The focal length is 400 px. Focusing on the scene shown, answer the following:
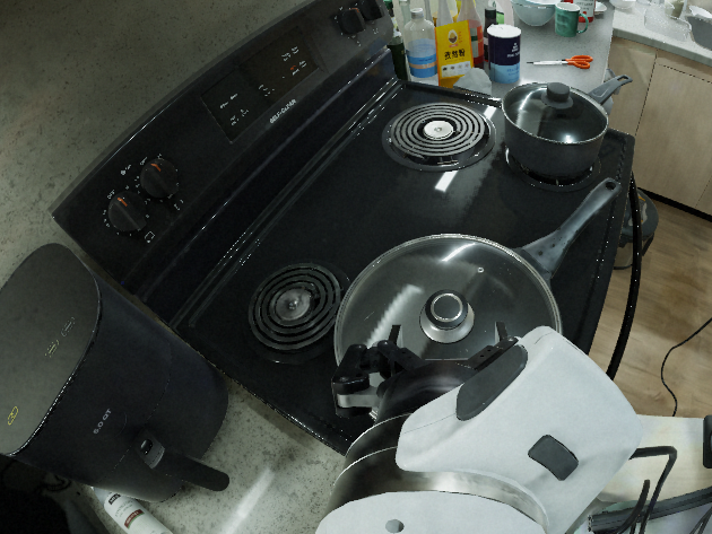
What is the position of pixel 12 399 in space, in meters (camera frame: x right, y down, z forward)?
(-0.384, 0.151, 0.310)

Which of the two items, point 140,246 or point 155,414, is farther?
point 140,246

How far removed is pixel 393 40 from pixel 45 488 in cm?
114.6

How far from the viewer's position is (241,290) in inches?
25.04

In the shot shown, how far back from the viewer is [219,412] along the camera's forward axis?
54.2 cm

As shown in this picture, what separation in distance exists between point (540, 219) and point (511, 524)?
0.574 meters

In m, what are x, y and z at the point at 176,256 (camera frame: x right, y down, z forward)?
(-0.280, -0.014, 0.579)

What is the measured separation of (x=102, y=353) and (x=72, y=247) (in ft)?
0.912

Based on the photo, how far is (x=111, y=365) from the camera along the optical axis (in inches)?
14.23

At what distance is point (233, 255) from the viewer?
2.194ft

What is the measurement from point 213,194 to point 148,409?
32.8 cm

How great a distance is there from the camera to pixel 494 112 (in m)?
0.765

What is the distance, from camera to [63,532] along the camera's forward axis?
363 mm

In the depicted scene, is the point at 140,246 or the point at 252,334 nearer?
the point at 140,246

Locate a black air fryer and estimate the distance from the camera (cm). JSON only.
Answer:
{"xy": [38, 392], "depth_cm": 31.1}

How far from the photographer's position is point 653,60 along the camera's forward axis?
1.033 m

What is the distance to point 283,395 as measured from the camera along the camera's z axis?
20.17 inches

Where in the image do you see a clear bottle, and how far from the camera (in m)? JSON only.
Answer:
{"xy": [422, 58], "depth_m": 0.850}

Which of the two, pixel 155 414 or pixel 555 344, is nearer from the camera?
pixel 555 344
